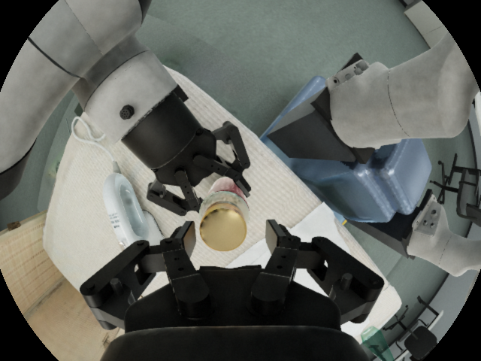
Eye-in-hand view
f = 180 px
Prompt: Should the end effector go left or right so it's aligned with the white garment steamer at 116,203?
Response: left

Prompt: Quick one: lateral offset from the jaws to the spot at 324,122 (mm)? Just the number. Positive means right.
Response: 182

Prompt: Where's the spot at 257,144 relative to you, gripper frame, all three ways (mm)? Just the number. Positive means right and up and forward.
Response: [48, 84, 166]

